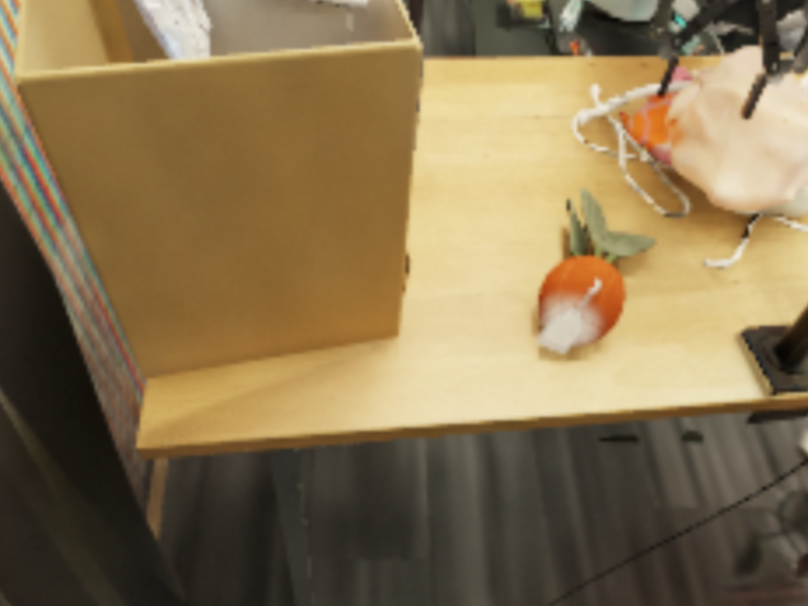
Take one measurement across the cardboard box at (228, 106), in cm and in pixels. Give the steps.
Physical size ≈ 24.7 cm
Endpoints: (25, 106), (418, 106)
Size in the image = 418 − 25 = 393 px
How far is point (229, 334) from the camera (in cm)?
62.8
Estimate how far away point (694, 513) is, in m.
1.53
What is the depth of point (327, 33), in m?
0.55
